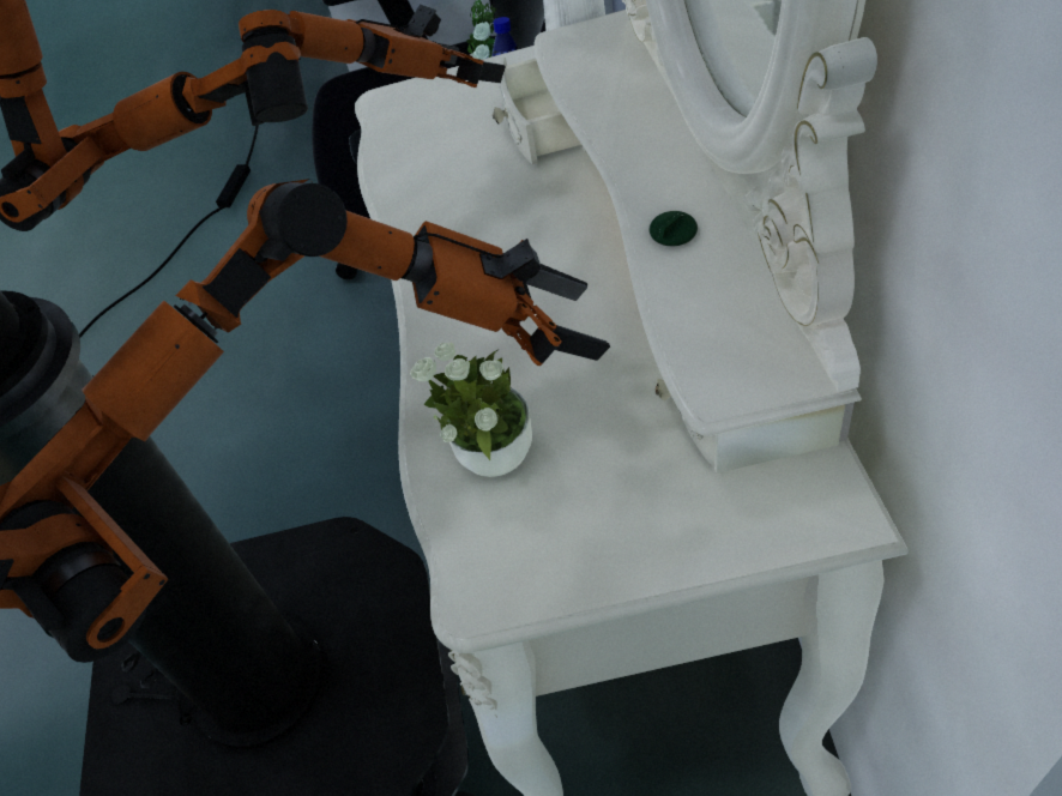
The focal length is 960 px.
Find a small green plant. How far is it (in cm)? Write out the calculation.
Position in the image: (494, 426)
Edges: (444, 343), (510, 471)
Size in pixels = √((510 - 444)² + (471 - 343)²) = 144 px
Real size ≈ 15.5 cm
Depth = focal length · real size / size in pixels = 960 · 15.5 / 144 = 103.3 cm
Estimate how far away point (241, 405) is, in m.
2.24
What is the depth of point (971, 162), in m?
0.70
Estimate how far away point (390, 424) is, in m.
2.11
